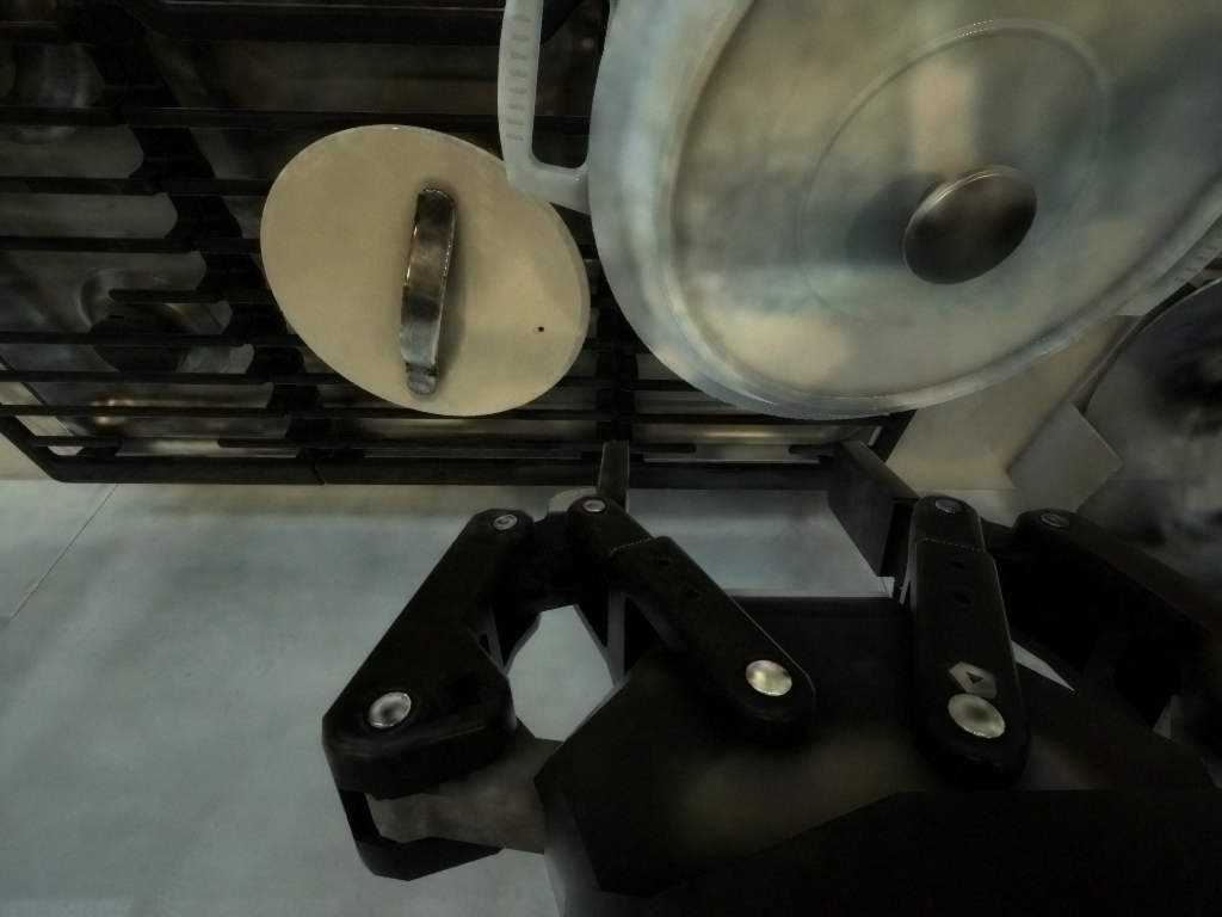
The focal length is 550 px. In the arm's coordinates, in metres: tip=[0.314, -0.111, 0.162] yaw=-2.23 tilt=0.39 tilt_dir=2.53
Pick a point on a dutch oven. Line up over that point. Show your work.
Dutch oven: pixel (539, 180)
Spot straight below the gripper: (697, 313)
Error right in the picture ≈ -0.061 m
Error up in the picture ≈ 0.043 m
Picture right, in the arm's axes = (cos(yaw), sin(yaw)) = (cos(-2.23), sin(-2.23)) = (-0.612, -0.790)
Picture up, in the arm's axes = (-sin(yaw), cos(yaw)) = (0.790, -0.612)
Move = error right × picture right + error up × picture up = -0.061 × (-0.612, -0.790) + 0.043 × (0.790, -0.612) = (0.071, 0.022) m
Target = tip + move = (0.314, -0.111) + (0.071, 0.022) = (0.385, -0.089) m
Length of the move = √(0.071² + 0.022²) = 0.074 m
Lined up already (within 0.02 m)? 0.074 ≥ 0.02, so no
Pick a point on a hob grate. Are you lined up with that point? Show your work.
Hob grate: pixel (303, 19)
Spot straight below the gripper: (697, 313)
Error right in the picture ≈ -0.177 m
Error up in the picture ≈ 0.079 m
Picture right, in the arm's axes = (cos(yaw), sin(yaw)) = (cos(-2.23), sin(-2.23)) = (-0.612, -0.790)
Picture up, in the arm's axes = (-sin(yaw), cos(yaw)) = (0.790, -0.612)
Move = error right × picture right + error up × picture up = -0.177 × (-0.612, -0.790) + 0.079 × (0.790, -0.612) = (0.171, 0.091) m
Target = tip + move = (0.314, -0.111) + (0.171, 0.091) = (0.485, -0.020) m
Length of the move = √(0.171² + 0.091²) = 0.194 m
Lined up (within 0.02 m)? 0.194 ≥ 0.02, so no
